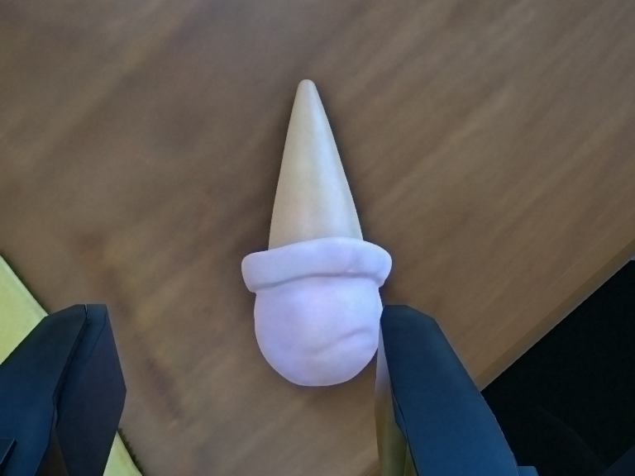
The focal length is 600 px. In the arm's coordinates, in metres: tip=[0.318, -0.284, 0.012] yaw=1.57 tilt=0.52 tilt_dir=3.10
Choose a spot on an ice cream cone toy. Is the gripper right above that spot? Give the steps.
Ice cream cone toy: pixel (305, 297)
Going straight down, the gripper lands at: (262, 324)
Gap right in the picture ≈ 0.012 m
Gap up in the picture ≈ 0.007 m
Picture right, in the arm's axes = (cos(yaw), sin(yaw)) = (cos(1.57), sin(1.57)) = (0.001, 1.000)
Picture up, in the arm's axes = (-sin(yaw), cos(yaw)) = (-1.000, 0.001)
Move = gap right · picture right + gap up · picture up = 0.012 · (0.001, 1.000) + 0.007 · (-1.000, 0.001) = (-0.007, 0.012) m
Goal = tip + move = (0.318, -0.284) + (-0.007, 0.012) = (0.311, -0.272) m
Distance to move = √((-0.007)² + 0.012²) = 0.014 m
Lined up (within 0.02 m)? 0.014 < 0.02, so yes
